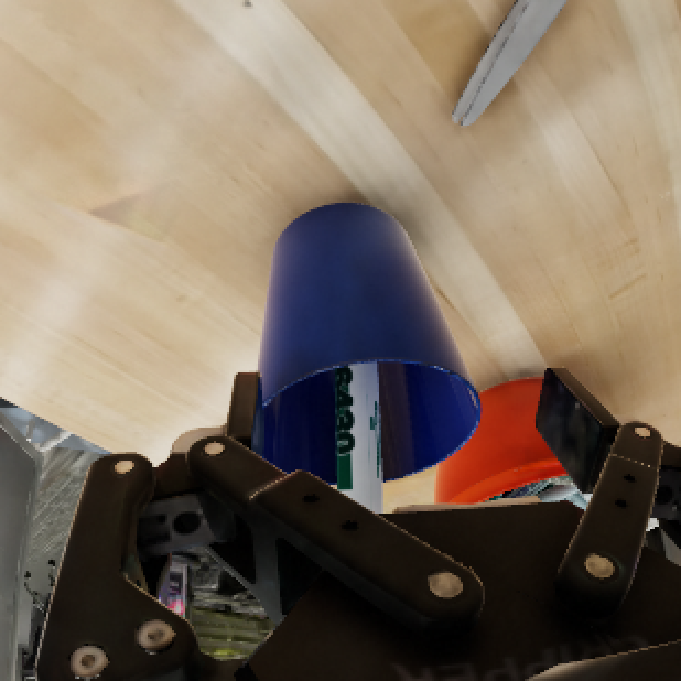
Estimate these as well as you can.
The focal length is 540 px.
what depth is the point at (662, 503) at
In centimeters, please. around 11.4 cm
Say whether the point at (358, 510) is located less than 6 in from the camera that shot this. yep
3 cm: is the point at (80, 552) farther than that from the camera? yep
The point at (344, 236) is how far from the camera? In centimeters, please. around 20.1 cm
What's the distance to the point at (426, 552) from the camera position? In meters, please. around 0.075 m
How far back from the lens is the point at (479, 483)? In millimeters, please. around 282 mm
